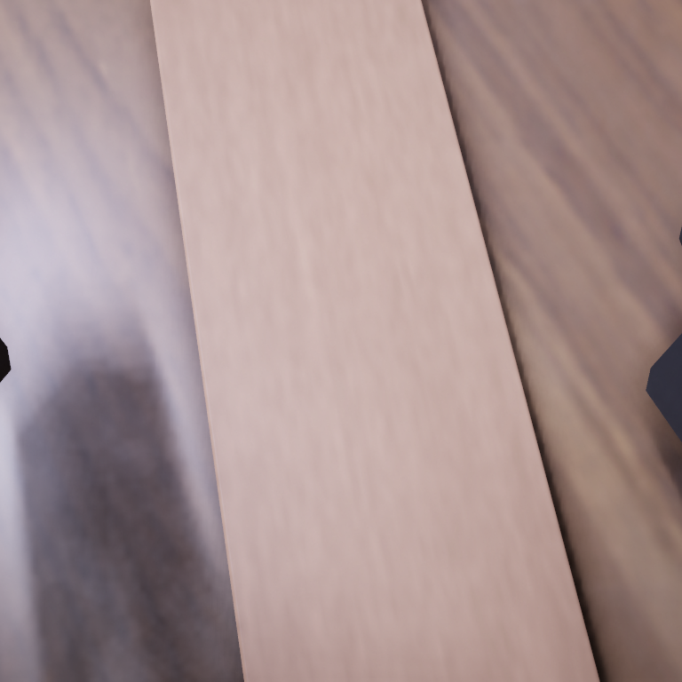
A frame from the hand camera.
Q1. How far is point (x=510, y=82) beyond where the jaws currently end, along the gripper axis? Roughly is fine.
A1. 3 centimeters

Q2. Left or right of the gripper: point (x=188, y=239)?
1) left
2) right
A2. 1) left

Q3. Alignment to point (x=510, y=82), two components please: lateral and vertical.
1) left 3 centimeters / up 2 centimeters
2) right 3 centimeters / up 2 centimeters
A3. 2) right 3 centimeters / up 2 centimeters

